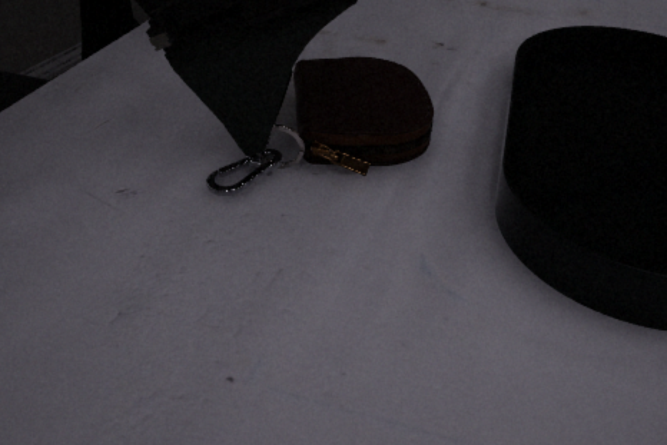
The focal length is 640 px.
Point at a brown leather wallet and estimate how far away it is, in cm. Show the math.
Location: (345, 102)
Edges: (296, 116), (433, 116)
Size in the image = 433 - 296 = 137 px
Actual size ≈ 8.5 cm
Distance from the camera = focal length × actual size / size in the image = 640 × 8.5 / 137 = 39.7 cm
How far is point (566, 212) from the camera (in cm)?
35.5
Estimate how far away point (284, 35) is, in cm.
31.3
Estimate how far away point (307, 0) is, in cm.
29.3
